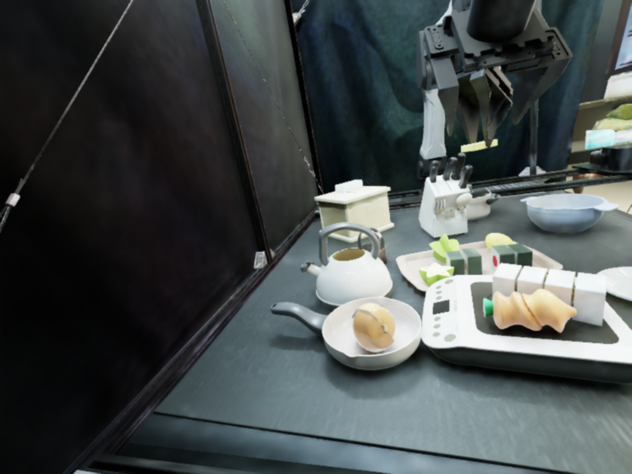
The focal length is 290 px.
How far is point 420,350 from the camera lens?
33.9 cm

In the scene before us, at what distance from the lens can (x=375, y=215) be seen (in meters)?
0.759

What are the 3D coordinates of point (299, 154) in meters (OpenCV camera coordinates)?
(-0.059, -0.287, 1.017)

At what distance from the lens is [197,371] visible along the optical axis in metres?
0.375

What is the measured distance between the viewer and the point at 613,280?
15.39 inches

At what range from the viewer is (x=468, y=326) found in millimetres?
312

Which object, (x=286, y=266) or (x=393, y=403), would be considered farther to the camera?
(x=286, y=266)

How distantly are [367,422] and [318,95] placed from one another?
1102 mm

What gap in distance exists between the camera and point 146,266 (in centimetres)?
36.1

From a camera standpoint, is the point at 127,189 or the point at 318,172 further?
the point at 318,172

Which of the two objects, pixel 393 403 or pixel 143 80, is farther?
pixel 143 80

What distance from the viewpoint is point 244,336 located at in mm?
429

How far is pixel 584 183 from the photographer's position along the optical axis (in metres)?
0.833

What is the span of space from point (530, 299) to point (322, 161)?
99.5cm

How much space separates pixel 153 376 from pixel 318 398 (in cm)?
21.3

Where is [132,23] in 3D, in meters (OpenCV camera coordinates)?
(-0.237, -0.275, 0.378)

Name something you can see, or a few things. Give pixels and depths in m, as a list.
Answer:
- blue pot (566, 213): 0.535 m
- white kettle (369, 274): 0.436 m
- white knife block (427, 218): 0.672 m
- toy fruit (362, 327): 0.328 m

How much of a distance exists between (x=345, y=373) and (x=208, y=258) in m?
0.284
